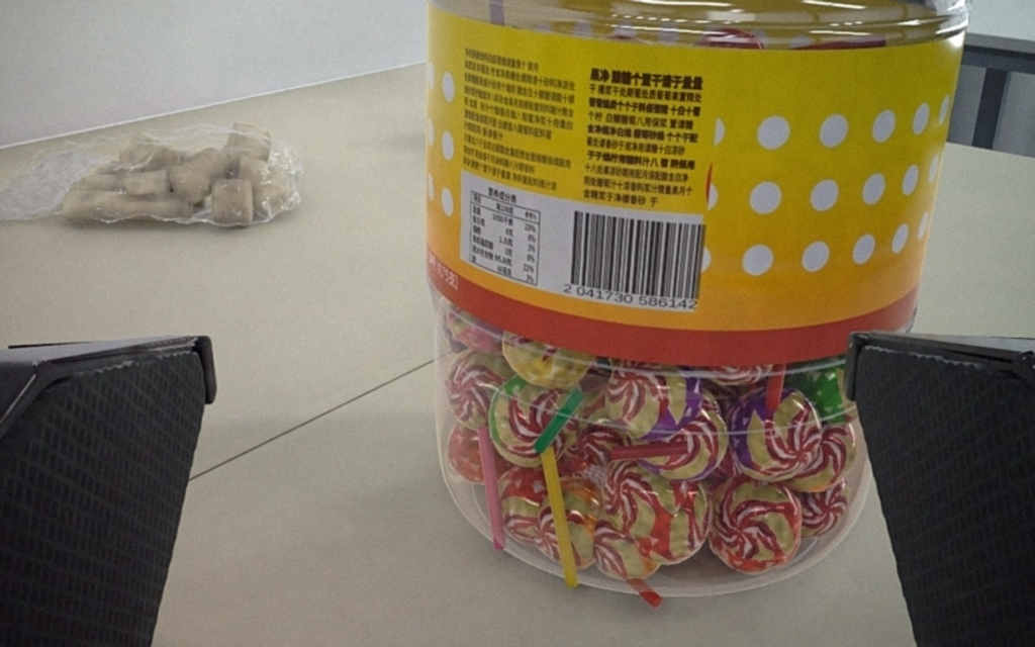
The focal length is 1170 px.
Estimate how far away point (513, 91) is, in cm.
28.0
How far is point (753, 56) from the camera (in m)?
0.258
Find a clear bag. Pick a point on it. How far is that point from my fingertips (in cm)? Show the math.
Where the fingertips would meet: pixel (532, 365), depth ≈ 9.6 cm
Clear bag: pixel (164, 170), depth ≈ 60.3 cm
Forward = object depth - fingertip depth = 60.3 - 9.6 = 50.7 cm
Right of the fingertips ≈ -18.4 cm
Down from the fingertips ≈ -8.3 cm
Distance = √(forward² + right² + down²) = √(50.7² + (-18.4)² + (-8.3)²) = 54.6 cm
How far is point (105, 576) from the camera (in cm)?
7.2
